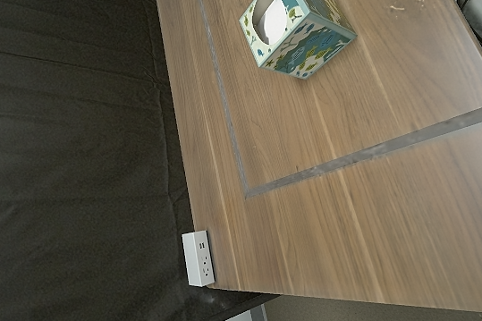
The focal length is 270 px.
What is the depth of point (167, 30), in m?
1.024
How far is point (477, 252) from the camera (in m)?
0.327
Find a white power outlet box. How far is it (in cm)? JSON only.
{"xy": [202, 263], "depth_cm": 74.7}
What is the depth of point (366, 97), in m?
0.435
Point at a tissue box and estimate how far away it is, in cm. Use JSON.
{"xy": [308, 13], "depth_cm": 37.5}
